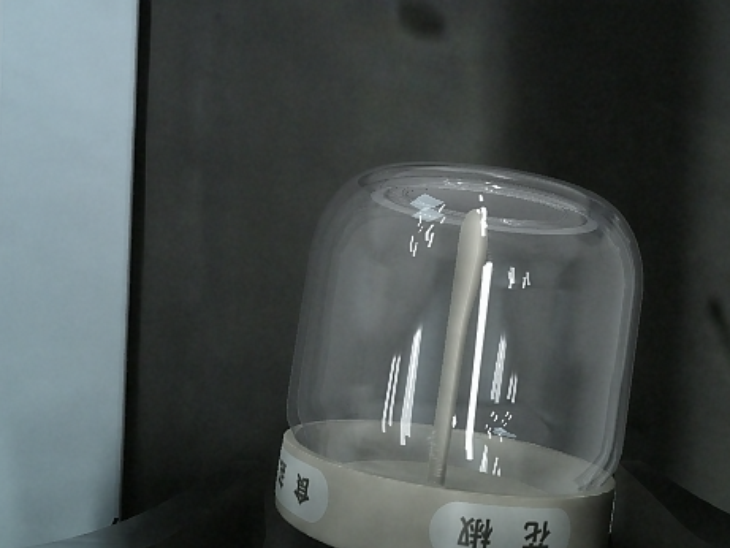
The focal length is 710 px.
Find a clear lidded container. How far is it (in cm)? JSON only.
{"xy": [490, 303], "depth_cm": 13.5}
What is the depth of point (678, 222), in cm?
25.9
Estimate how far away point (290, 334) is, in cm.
19.6
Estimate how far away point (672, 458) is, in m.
0.260
